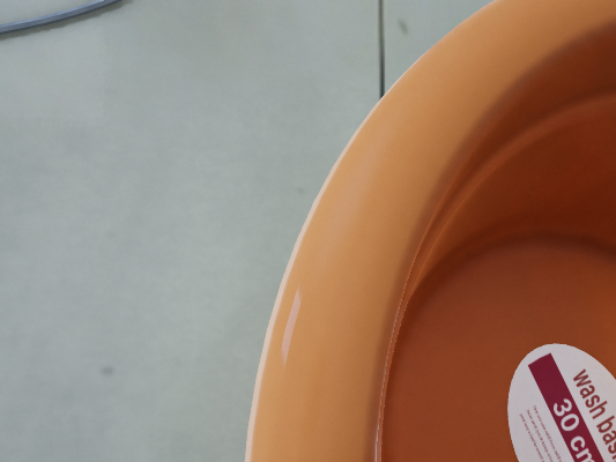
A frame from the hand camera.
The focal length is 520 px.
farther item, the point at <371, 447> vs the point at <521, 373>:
the point at <521, 373>
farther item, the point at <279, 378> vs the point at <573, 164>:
the point at <573, 164>
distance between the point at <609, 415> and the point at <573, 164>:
0.114 m
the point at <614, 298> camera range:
0.245 m
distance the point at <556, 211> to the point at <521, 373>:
0.074 m
